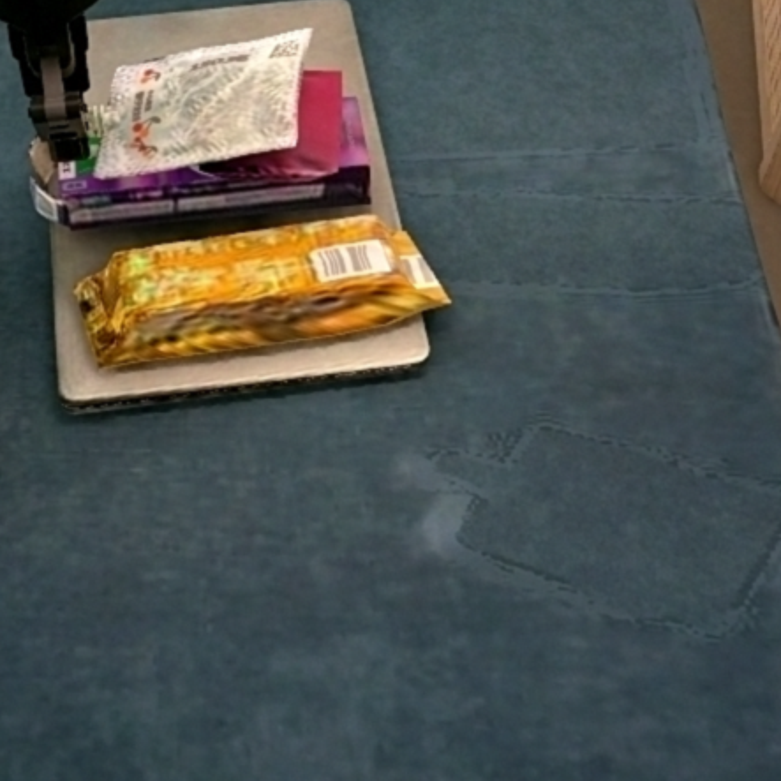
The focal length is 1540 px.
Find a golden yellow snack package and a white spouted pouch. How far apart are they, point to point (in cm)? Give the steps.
Golden yellow snack package: at (260, 272), depth: about 86.7 cm
White spouted pouch: at (244, 87), depth: about 85.6 cm
Difference across the image: about 10.3 cm
Depth difference = 86.7 - 85.6 = 1.1 cm
Total distance = sqrt(difference across the image^2 + depth difference^2) = sqrt(10.3^2 + 1.1^2) = 10.4 cm
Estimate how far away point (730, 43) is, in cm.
209.1
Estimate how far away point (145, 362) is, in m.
0.88
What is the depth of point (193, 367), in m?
0.88
